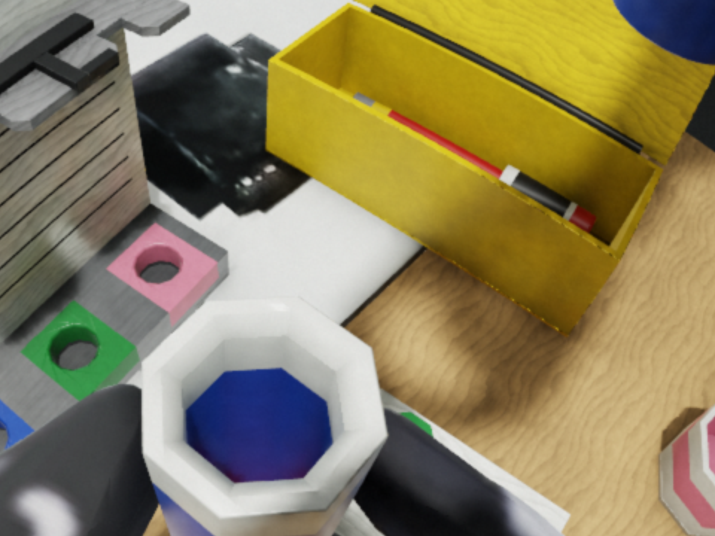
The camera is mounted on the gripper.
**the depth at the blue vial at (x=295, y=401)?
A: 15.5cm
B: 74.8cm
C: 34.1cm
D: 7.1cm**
D

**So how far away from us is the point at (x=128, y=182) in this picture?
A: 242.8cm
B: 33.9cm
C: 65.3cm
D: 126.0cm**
B

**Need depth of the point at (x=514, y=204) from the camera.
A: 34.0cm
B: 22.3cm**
A

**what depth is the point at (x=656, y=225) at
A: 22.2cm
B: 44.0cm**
B

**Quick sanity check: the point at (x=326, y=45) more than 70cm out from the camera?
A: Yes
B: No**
B

